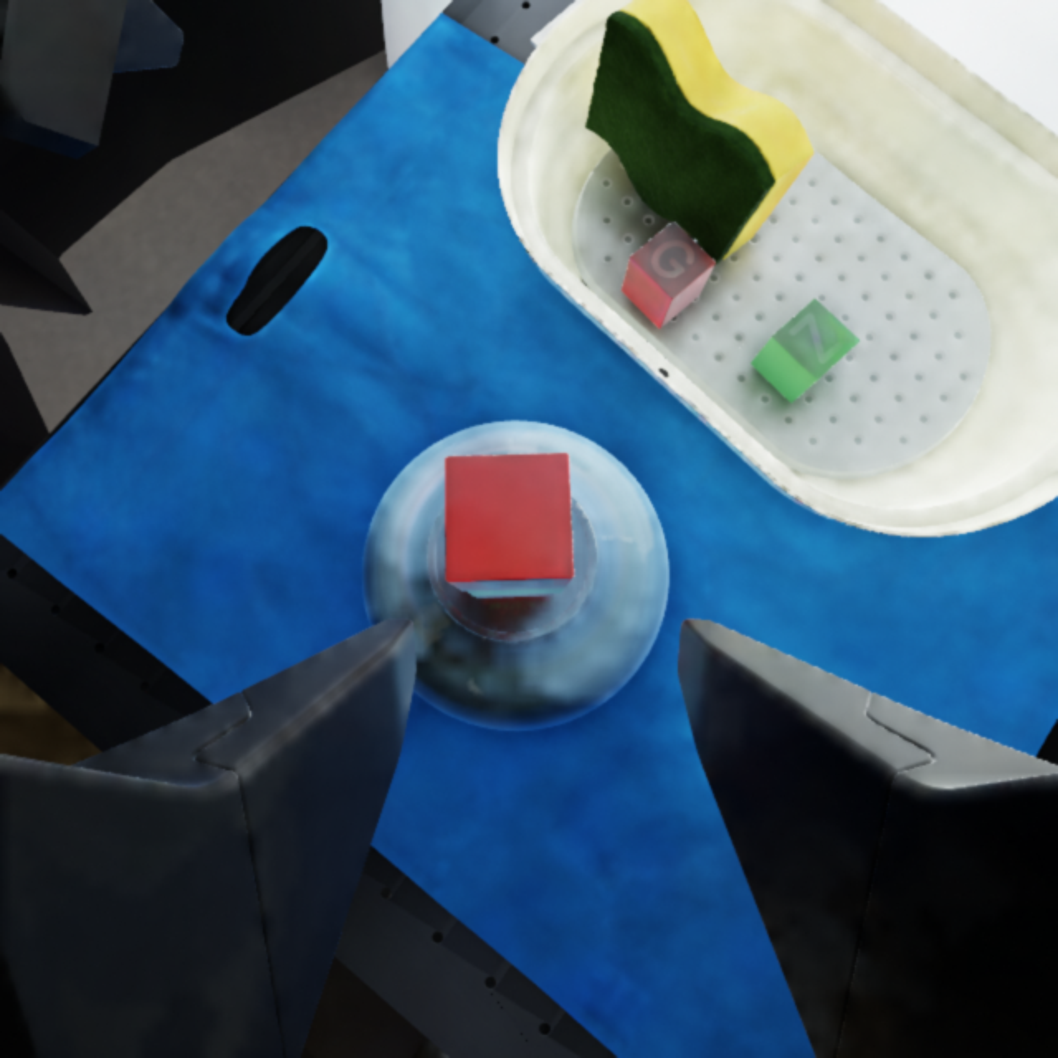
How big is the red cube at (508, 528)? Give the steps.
Real span ≈ 3.5 cm
Edges: (506, 454), (510, 589)
Span in the image = √((510 − 506)² + (589 − 454)²) = 135 px
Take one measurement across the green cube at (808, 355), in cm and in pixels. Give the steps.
Real span ≈ 3.0 cm
Edges: (780, 327), (826, 373)
Span in the image = √((826 − 780)² + (373 − 327)²) = 65 px
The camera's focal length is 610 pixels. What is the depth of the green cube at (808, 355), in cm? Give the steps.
Distance from the camera = focal length × real span / span in the image = 610 × 3.0 / 65 = 28.2 cm
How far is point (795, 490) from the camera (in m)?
0.264
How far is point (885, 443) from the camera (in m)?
0.306
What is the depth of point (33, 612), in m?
0.300
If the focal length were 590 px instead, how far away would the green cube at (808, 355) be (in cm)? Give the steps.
Distance from the camera = focal length × real span / span in the image = 590 × 3.0 / 65 = 27.2 cm
